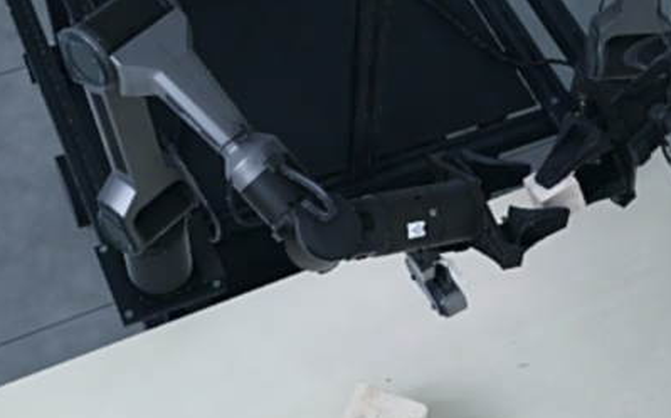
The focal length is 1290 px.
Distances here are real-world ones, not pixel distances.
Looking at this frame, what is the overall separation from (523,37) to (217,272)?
551mm

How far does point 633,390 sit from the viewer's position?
1463 millimetres

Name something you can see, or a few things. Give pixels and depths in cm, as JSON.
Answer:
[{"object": "wooden cube", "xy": [545, 198], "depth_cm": 120.3}]

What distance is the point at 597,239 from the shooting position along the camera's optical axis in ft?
5.180

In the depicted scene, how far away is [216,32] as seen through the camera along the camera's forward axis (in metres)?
1.767

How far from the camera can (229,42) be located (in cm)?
175.7

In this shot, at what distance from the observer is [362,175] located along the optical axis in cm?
163.6

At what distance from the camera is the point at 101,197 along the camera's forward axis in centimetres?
136.1

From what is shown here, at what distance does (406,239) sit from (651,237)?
21.16 inches

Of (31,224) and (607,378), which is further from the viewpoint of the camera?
(31,224)

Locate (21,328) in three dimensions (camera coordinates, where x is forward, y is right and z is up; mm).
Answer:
(2346, -558, -212)

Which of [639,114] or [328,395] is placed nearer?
[639,114]

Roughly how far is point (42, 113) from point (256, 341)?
127.7 cm

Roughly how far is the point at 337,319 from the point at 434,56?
43.6 centimetres

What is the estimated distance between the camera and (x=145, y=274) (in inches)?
57.20

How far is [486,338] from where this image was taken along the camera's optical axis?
4.916ft

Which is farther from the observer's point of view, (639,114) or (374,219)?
(639,114)

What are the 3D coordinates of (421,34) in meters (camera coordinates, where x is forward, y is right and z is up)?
(1.774, 0.118, 0.240)
